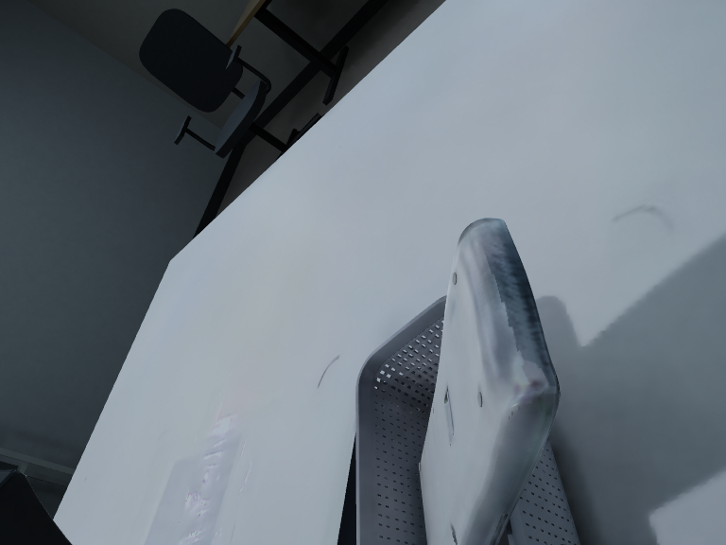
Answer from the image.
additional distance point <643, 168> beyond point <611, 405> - 5.7 centimetres
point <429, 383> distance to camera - 36.8 centimetres
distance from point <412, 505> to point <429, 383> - 7.9 centimetres
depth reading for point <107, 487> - 88.3 centimetres
